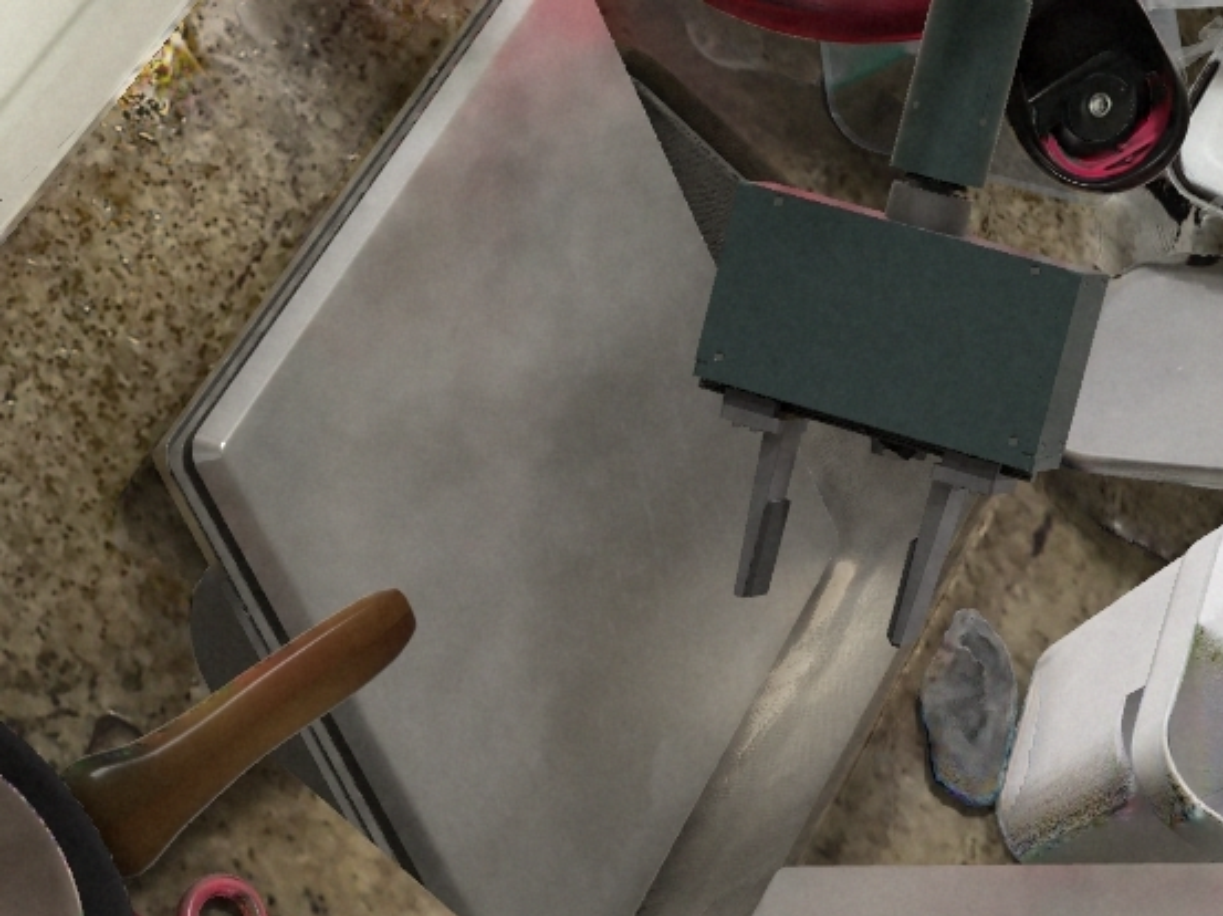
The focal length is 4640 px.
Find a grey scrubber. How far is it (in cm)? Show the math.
Position in the image: (963, 713)
Endpoints: (953, 622), (988, 805)
Apparent size = √((988 - 953)² + (805 - 622)²) = 186 px
Physical size ≈ 8.8 cm
Distance = focal length × physical size / apparent size = 4640 × 8.8 / 186 = 219.5 cm
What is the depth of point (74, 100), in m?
2.73
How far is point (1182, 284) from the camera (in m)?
2.26
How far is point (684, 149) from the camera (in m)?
2.19
